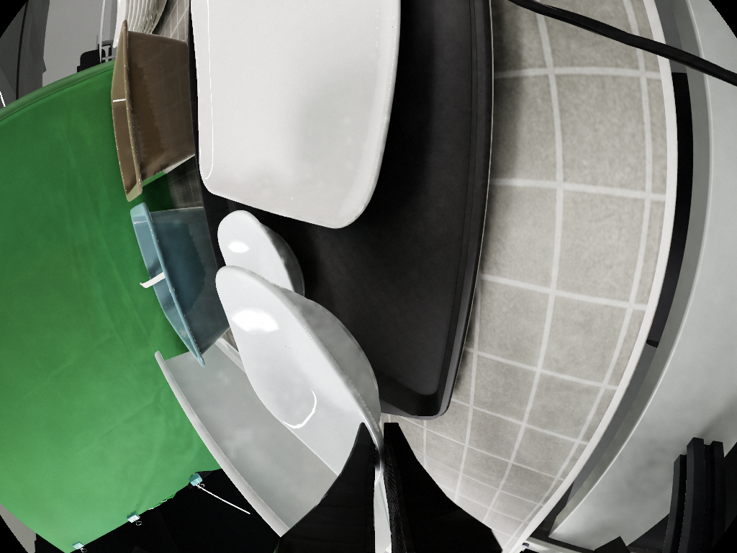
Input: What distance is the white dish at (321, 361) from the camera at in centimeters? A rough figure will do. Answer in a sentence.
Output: The distance between the camera and the white dish at (321, 361) comes out to 16 centimetres.
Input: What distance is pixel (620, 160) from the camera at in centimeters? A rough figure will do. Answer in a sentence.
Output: The distance between the camera and pixel (620, 160) comes out to 8 centimetres.
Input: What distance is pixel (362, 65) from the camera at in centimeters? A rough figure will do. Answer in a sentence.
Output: The distance between the camera and pixel (362, 65) comes out to 13 centimetres.
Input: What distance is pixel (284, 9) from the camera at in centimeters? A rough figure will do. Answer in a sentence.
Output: The distance between the camera and pixel (284, 9) comes out to 14 centimetres.
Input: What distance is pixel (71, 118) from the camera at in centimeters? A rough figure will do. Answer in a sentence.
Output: The distance between the camera and pixel (71, 118) comes out to 31 centimetres.
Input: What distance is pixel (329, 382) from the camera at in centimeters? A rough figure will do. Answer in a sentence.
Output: The distance between the camera and pixel (329, 382) comes out to 16 centimetres.
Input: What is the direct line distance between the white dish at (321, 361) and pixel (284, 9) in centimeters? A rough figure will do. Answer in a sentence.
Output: distance from the white dish at (321, 361) to pixel (284, 9) is roughly 22 centimetres
